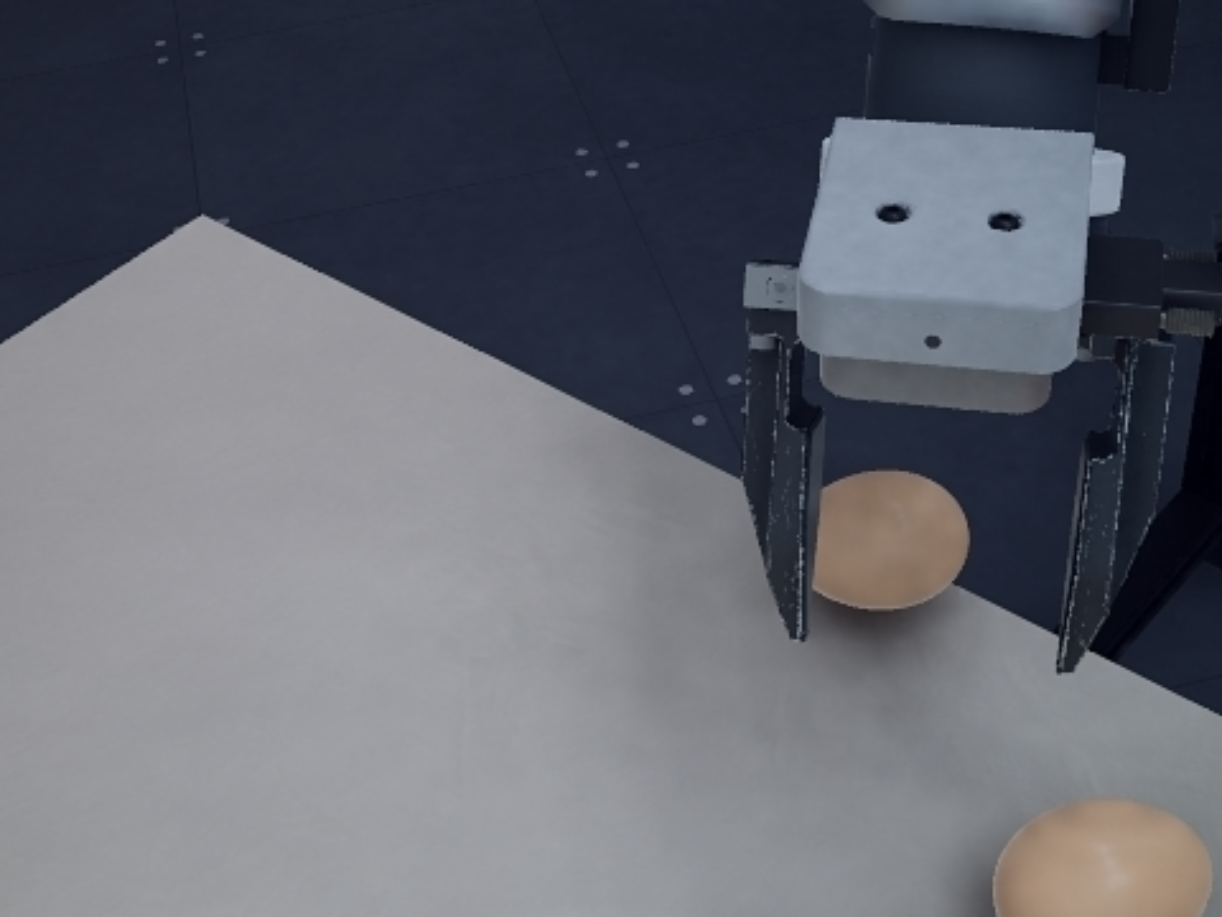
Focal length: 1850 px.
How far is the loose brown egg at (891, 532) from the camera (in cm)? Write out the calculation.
True span ≈ 3.8 cm
Edge pixels: (891, 471), (891, 608)
Apparent span = 608 − 471 = 137 px
Distance from the camera = focal length × true span / apparent span = 1850 × 3.8 / 137 = 51.3 cm
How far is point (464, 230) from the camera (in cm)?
216.7
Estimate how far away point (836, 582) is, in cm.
51.5
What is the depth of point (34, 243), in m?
2.218
